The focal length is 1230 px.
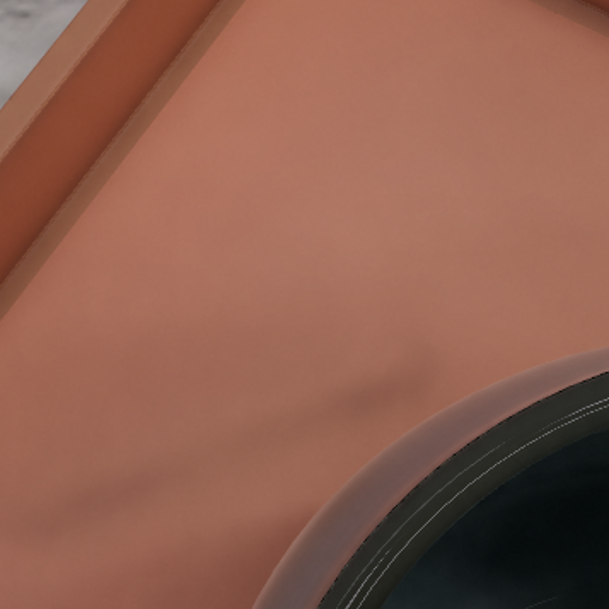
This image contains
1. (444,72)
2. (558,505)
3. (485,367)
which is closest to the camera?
(558,505)

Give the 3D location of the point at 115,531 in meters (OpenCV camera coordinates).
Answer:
(-0.031, 0.038, 0.202)

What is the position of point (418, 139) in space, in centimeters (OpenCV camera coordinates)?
(2.0, -3.0, 22.2)

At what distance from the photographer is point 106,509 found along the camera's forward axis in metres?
0.204

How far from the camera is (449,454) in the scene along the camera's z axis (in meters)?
0.092

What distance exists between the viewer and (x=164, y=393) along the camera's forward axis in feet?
0.689

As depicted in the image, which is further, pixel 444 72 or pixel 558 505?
pixel 444 72

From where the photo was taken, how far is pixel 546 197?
0.704 feet

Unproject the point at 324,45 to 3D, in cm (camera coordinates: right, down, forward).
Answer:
(0.4, -4.9, 23.2)

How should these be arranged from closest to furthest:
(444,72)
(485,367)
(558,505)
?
(558,505), (485,367), (444,72)

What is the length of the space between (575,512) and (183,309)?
0.081 m

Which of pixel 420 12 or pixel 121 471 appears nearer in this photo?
pixel 121 471

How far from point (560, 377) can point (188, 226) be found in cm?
13.0

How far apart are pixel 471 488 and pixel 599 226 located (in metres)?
0.131

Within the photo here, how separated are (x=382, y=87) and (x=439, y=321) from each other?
4.7cm

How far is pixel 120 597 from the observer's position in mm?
198

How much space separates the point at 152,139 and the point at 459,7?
0.062 metres

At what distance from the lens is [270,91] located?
0.230m

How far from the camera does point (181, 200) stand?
0.224 m

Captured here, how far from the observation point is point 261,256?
217 millimetres

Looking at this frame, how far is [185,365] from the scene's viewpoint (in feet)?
0.694

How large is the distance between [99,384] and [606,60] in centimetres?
10.7
